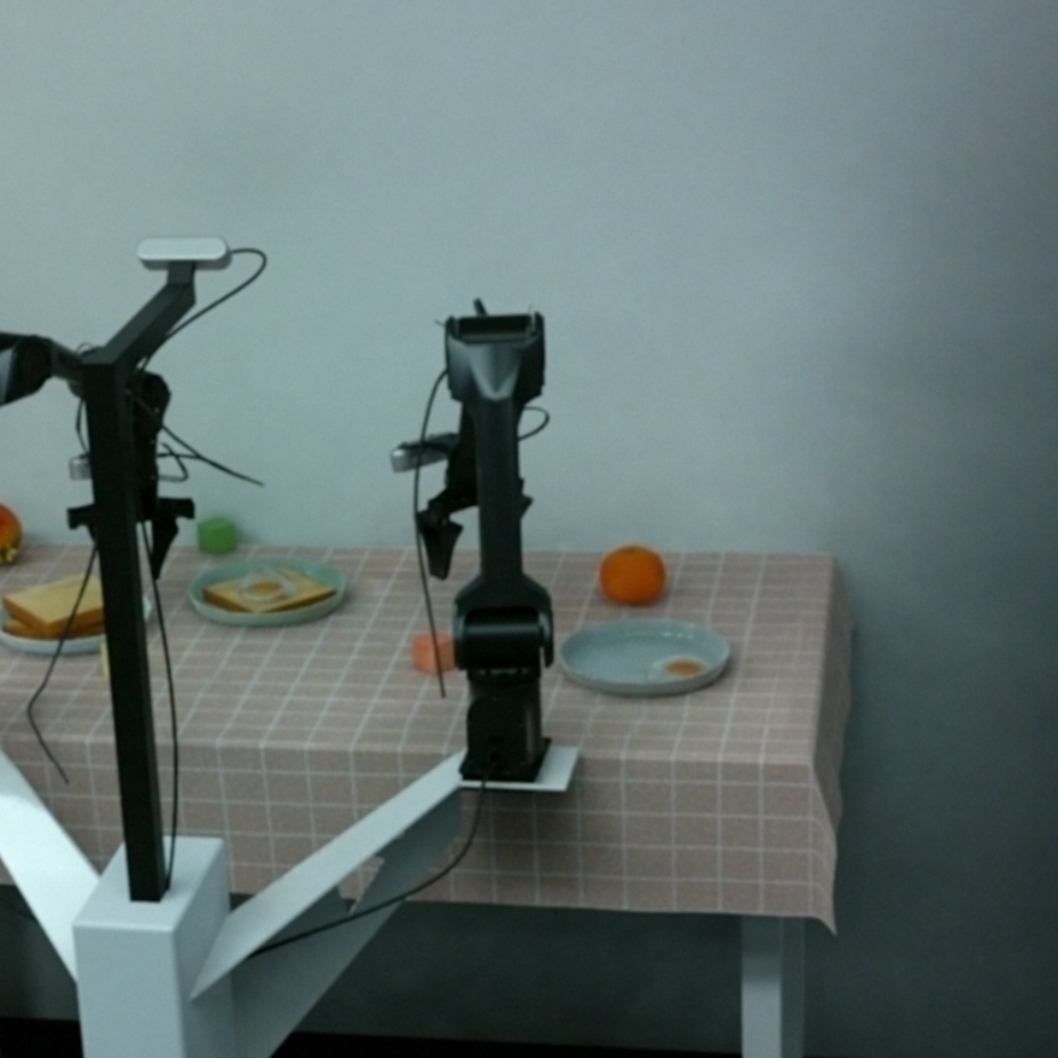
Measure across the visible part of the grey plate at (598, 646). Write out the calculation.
Physical size ≈ 17.8 cm
Edges: (559, 657), (727, 657)
Size in pixels = 727 - 559 = 168 px
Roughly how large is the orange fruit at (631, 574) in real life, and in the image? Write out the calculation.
Physical size ≈ 7.5 cm
Edges: (599, 574), (666, 574)
Size in pixels = 666 - 599 = 67 px
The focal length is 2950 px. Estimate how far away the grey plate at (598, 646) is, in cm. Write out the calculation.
Depth = focal length × physical size / size in pixels = 2950 × 17.8 / 168 = 312.6 cm
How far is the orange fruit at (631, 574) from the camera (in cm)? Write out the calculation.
Depth = focal length × physical size / size in pixels = 2950 × 7.5 / 67 = 330.2 cm
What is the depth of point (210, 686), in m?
3.178
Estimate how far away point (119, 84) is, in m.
3.424
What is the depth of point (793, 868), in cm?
294.6
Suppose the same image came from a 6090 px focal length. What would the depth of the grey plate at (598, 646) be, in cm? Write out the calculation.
Depth = focal length × physical size / size in pixels = 6090 × 17.8 / 168 = 645.2 cm
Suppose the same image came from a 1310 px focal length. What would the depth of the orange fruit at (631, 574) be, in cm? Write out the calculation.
Depth = focal length × physical size / size in pixels = 1310 × 7.5 / 67 = 146.6 cm
